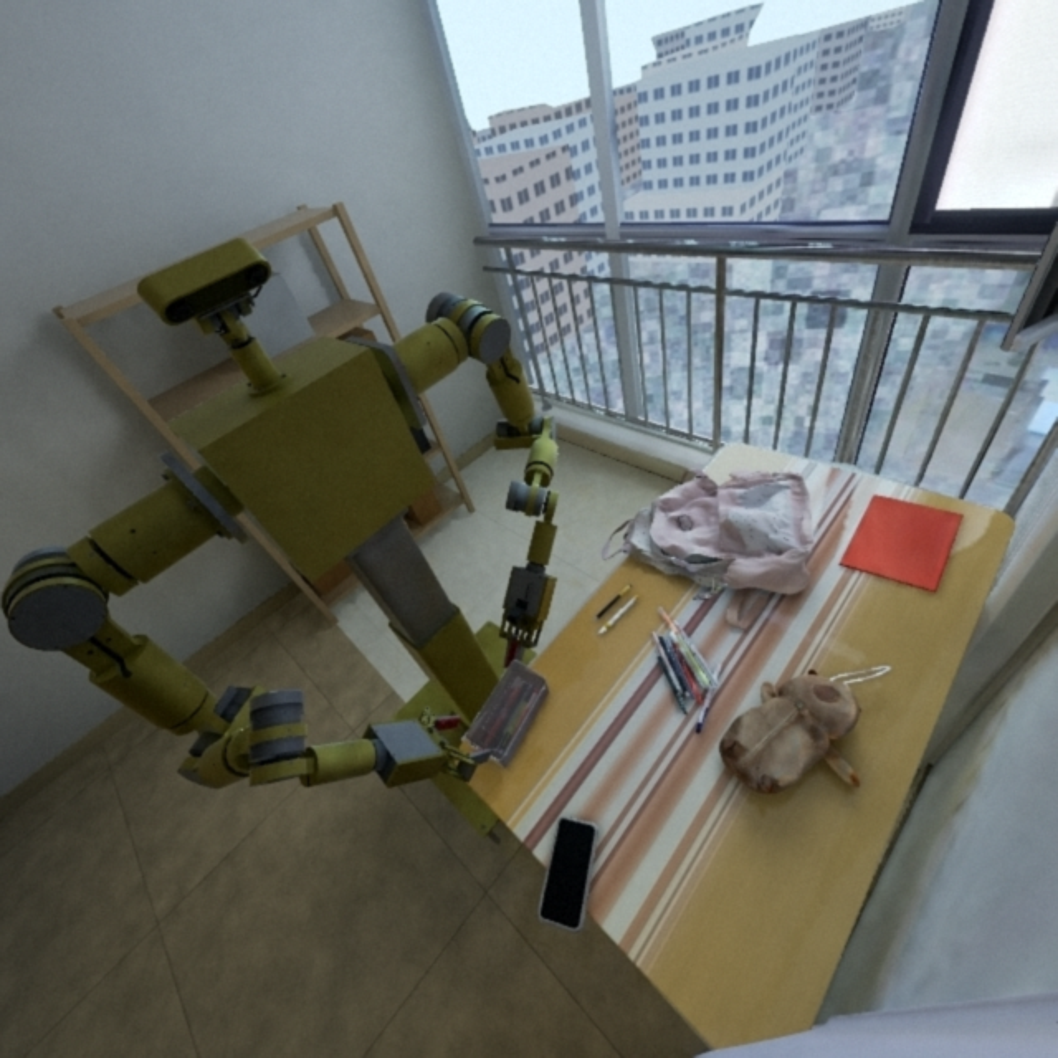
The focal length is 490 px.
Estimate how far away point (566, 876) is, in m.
0.814
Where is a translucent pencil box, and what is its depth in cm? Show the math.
Pixel: (516, 710)
Edges: (487, 701), (530, 725)
Size in pixels = sqrt((530 - 487)^2 + (725 - 701)^2) = 49 px
True size ≈ 10.4 cm
Distance = focal length * true size / size in pixels = 490 * 10.4 / 49 = 104.0 cm
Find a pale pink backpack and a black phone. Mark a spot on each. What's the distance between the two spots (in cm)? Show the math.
Pale pink backpack: pixel (772, 533), depth ≈ 109.6 cm
Black phone: pixel (556, 908), depth ≈ 78.8 cm
Difference across the image ≈ 77.6 cm
Depth difference = 109.6 - 78.8 = 30.8 cm
Distance = sqrt(difference across the image^2 + depth difference^2) = sqrt(77.6^2 + 30.8^2) = 83.5 cm
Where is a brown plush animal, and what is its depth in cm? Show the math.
Pixel: (824, 713)
Edges: (786, 681), (794, 783)
Size in pixels = sqrt((794 - 786)^2 + (783 - 681)^2) = 102 px
True size ≈ 17.9 cm
Distance = focal length * true size / size in pixels = 490 * 17.9 / 102 = 86.0 cm
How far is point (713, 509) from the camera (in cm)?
125.0
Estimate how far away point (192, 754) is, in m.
0.796
